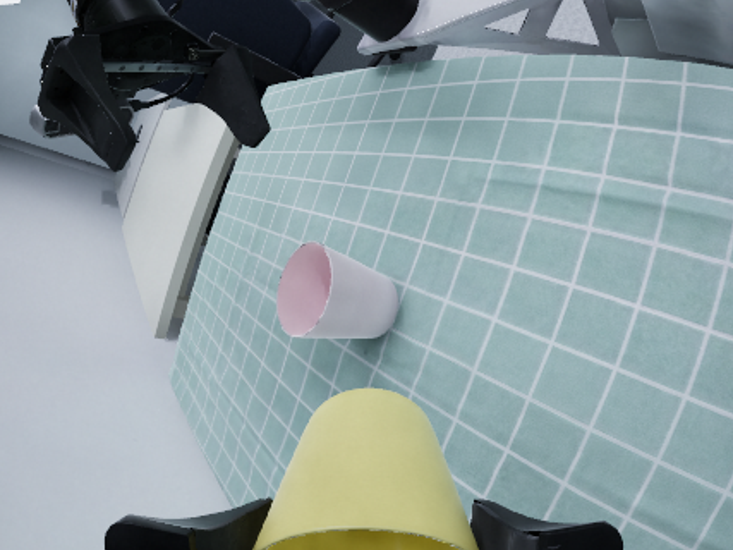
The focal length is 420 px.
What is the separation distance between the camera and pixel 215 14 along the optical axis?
1023 millimetres

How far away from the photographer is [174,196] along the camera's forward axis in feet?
3.505

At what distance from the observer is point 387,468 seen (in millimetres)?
118

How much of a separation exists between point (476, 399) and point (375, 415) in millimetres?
157

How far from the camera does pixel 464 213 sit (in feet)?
1.082

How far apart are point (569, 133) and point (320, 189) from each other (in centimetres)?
30.3

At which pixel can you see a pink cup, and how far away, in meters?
(320, 296), 0.375 meters

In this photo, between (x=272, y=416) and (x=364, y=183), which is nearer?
(x=364, y=183)

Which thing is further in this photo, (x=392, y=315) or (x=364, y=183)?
(x=364, y=183)

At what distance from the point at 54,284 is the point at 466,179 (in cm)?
108.7

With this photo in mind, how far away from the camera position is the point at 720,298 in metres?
0.177

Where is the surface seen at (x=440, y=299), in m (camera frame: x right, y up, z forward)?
(0.058, -0.019, 0.329)

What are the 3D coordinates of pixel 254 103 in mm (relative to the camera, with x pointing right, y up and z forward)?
(-76, 115, 264)

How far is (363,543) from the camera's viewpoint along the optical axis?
0.156m

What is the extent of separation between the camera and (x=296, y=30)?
3.924ft

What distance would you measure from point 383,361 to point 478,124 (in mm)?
220

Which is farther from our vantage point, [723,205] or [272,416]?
[272,416]

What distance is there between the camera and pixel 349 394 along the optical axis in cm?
16.8
